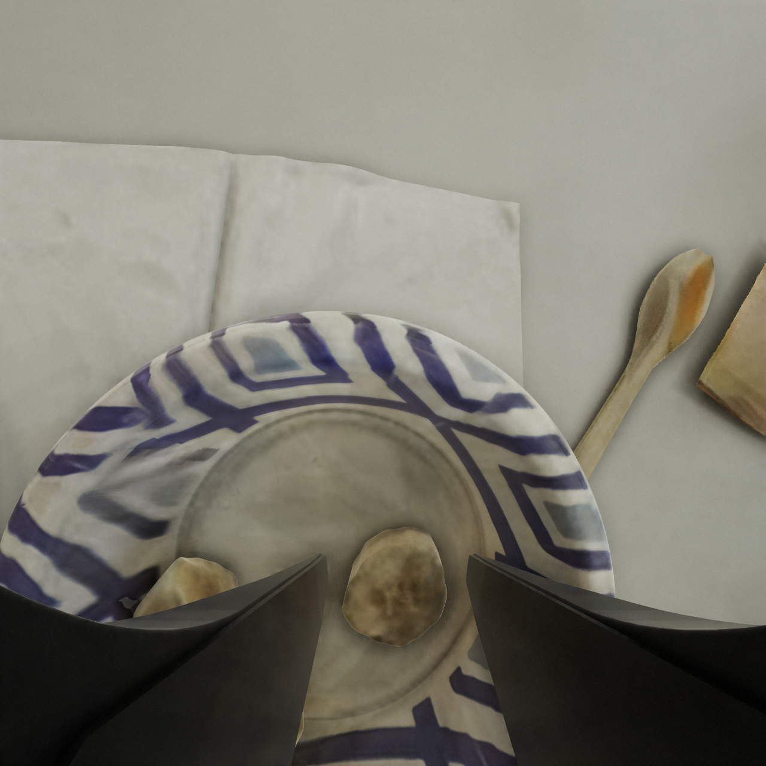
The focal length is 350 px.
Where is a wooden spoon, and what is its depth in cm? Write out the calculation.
Position in the image: (685, 273)
Edge pixels: (588, 478), (702, 251)
Span in the image = sqrt((702 - 588)^2 + (478 - 251)^2) = 254 px
Physical span ≈ 10.0 cm
Depth = focal length * physical span / span in the image = 350 * 10.0 / 254 = 13.8 cm
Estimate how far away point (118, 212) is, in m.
0.122
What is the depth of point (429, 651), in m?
0.118
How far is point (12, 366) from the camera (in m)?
0.116
